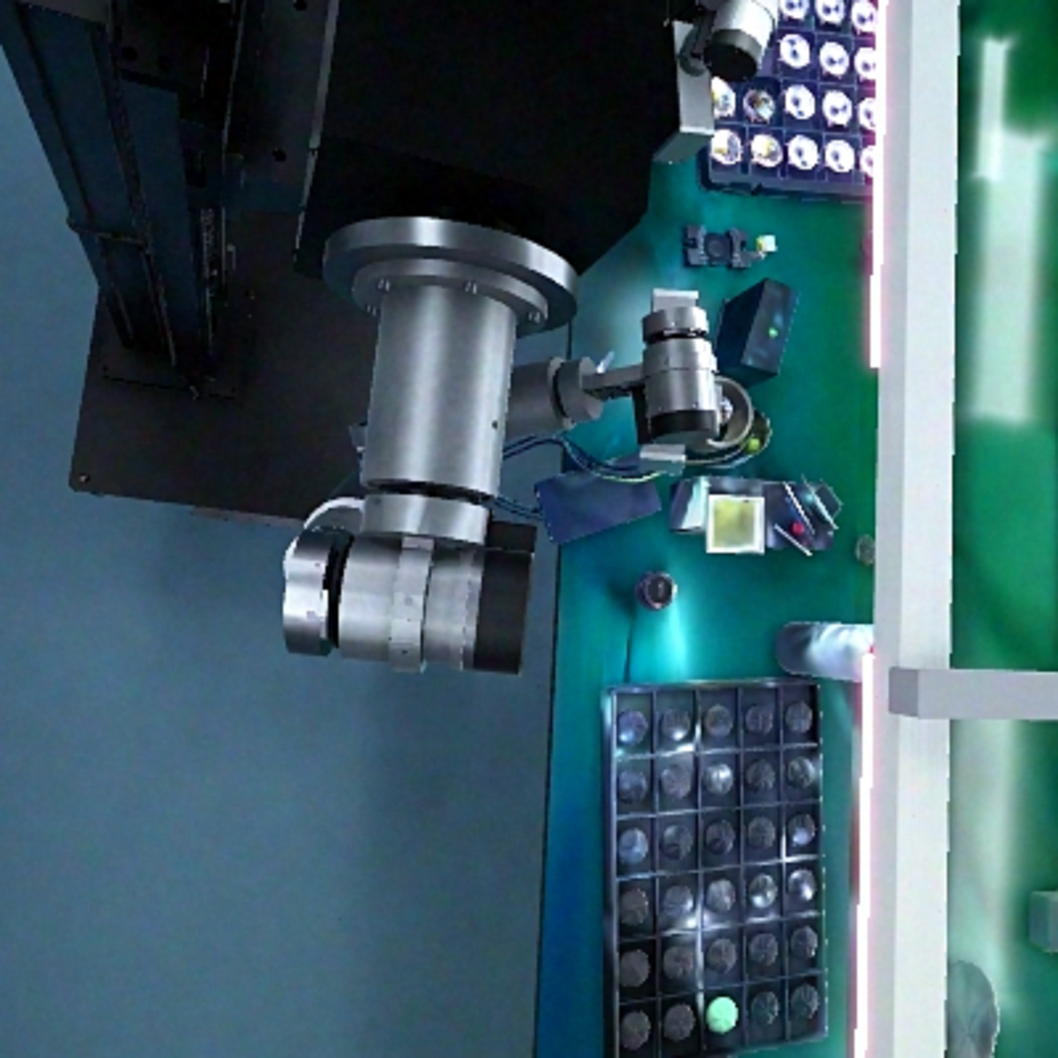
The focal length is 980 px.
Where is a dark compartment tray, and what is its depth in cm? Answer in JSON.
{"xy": [702, 958], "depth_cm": 116.6}
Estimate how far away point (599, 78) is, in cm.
54.5
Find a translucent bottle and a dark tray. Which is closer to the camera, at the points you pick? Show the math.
Translucent bottle: pixel (823, 641), depth: about 114.7 cm
Dark tray: pixel (826, 186), depth: about 130.5 cm
Depths: 114.7 < 130.5
Answer: translucent bottle
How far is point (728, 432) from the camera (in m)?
1.245
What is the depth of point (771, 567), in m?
1.261
